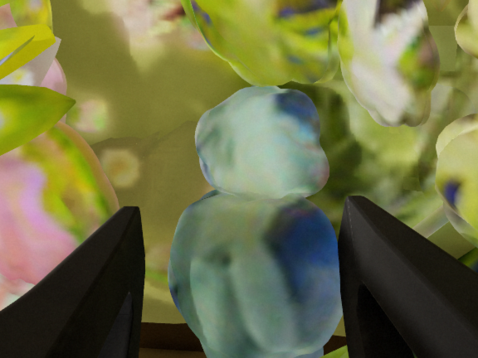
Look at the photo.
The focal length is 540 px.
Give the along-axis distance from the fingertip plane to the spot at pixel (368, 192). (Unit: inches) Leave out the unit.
1.0
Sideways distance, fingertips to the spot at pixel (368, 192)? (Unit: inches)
right by 1.2
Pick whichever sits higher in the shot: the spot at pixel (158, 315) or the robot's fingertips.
the robot's fingertips
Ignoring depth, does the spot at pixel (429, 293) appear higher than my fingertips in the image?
no
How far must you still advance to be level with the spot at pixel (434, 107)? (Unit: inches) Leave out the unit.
1.1
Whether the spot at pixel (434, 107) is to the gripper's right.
yes
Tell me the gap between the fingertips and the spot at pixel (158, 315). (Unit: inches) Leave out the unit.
2.3
